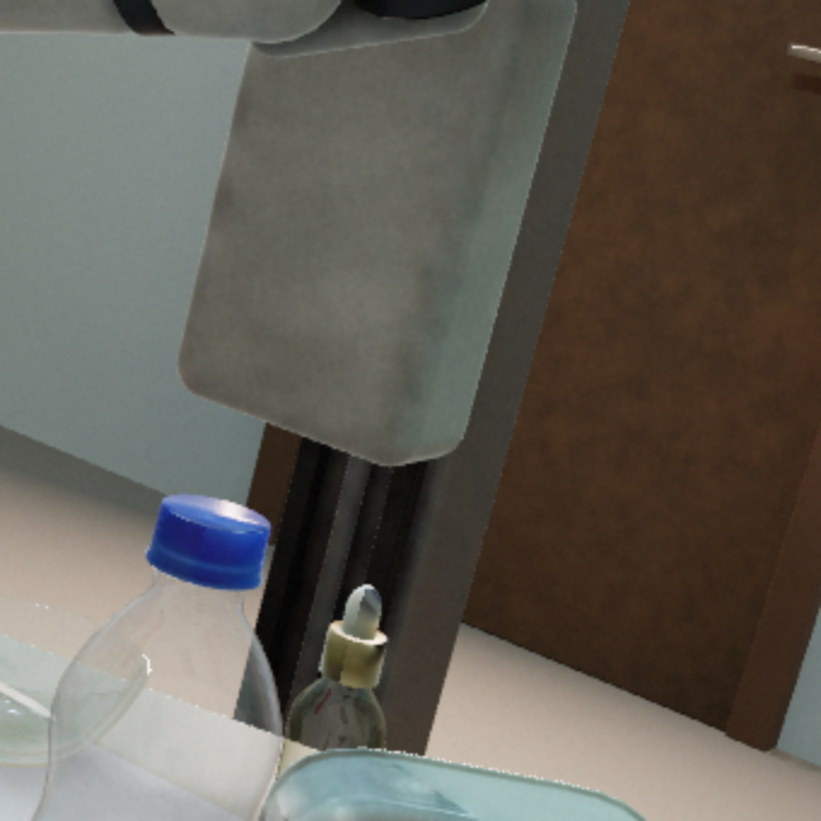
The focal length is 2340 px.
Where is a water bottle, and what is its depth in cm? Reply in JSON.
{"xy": [201, 742], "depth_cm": 63.3}
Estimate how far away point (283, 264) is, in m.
1.358
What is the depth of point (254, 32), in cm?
104.4
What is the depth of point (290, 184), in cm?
135.0
